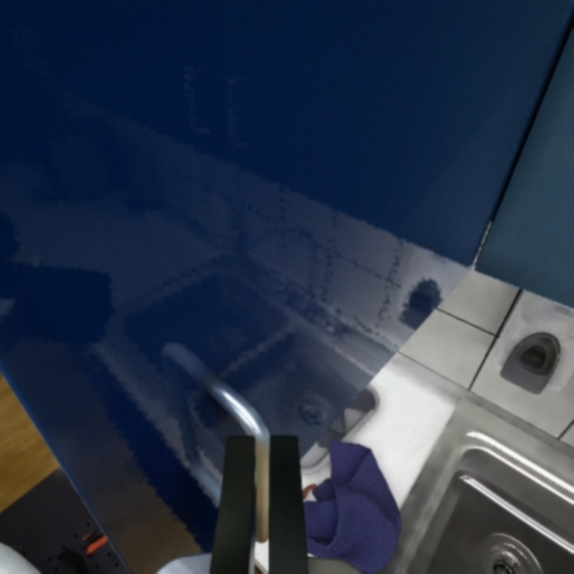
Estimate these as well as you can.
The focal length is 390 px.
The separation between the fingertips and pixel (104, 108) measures 9.1 cm.
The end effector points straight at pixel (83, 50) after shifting 3.1 cm to the left and 9.4 cm up.
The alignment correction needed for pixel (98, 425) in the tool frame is 4.7 cm to the left and 0.0 cm up.
